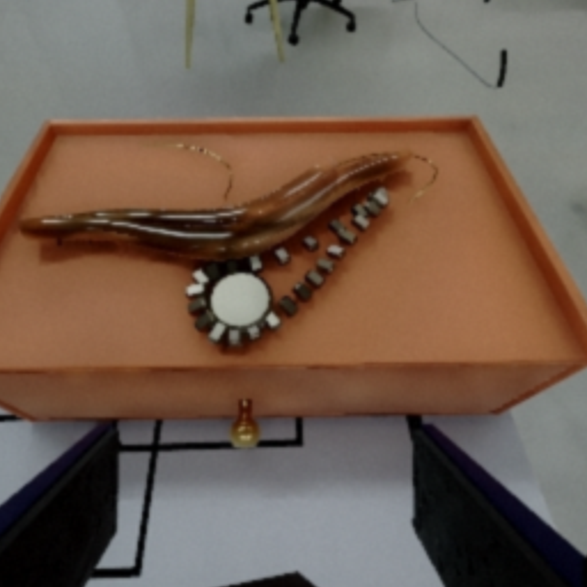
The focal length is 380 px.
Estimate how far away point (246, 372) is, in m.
0.14
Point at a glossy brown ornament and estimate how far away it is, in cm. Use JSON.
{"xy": [251, 218], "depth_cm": 15.5}
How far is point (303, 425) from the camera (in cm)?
19.6
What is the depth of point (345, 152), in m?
0.21
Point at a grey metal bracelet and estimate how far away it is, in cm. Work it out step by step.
Position in the image: (228, 308)
Opposite edges: (190, 315), (272, 289)
Size in the image = √((272 - 190)² + (315 - 289)²) = 86 px
True size ≈ 3.3 cm
Depth = focal length × true size / size in the image = 380 × 3.3 / 86 = 14.6 cm
